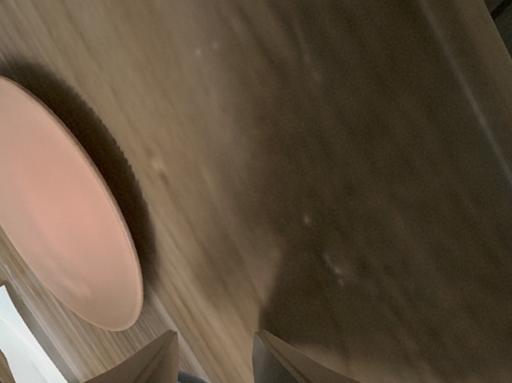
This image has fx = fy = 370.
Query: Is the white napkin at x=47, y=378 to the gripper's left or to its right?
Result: left
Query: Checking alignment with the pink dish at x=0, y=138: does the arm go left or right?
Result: left
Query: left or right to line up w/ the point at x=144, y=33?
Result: left
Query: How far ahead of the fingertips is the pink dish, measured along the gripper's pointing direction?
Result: 68 mm
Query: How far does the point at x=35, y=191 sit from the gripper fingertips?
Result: 93 mm
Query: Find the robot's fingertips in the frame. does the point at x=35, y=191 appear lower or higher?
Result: higher
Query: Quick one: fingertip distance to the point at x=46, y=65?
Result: 92 mm
